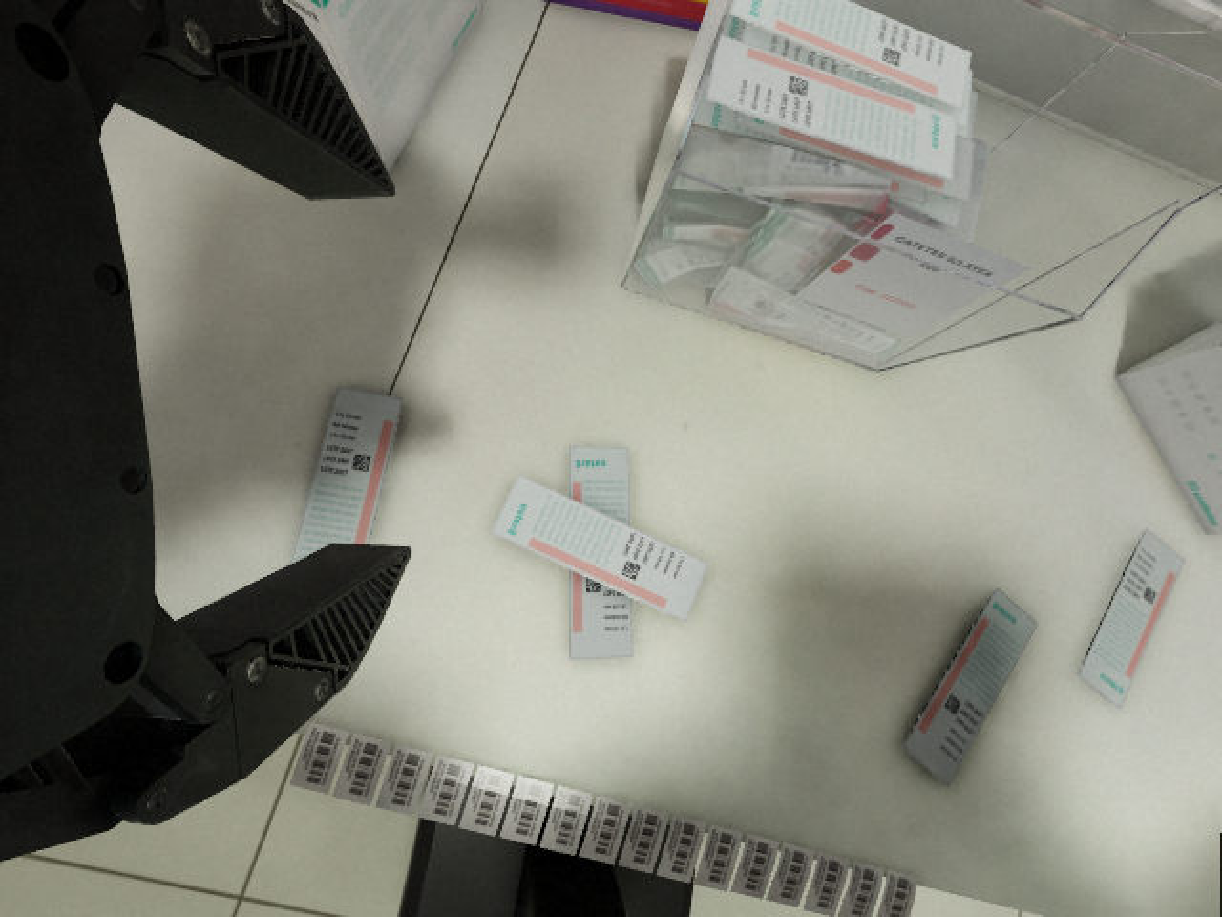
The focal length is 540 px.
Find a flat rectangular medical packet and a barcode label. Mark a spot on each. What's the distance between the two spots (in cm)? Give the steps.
Flat rectangular medical packet: at (619, 564), depth: about 31.5 cm
Barcode label: at (686, 843), depth: about 30.7 cm
Gap in the image plane: about 16.0 cm
Depth gap = 31.5 - 30.7 = 0.8 cm
Distance = sqrt(gap in the image plane^2 + depth gap^2) = sqrt(16.0^2 + 0.8^2) = 16.0 cm
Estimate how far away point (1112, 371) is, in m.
0.424
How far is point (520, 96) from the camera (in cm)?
38.1
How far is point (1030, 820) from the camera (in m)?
0.345
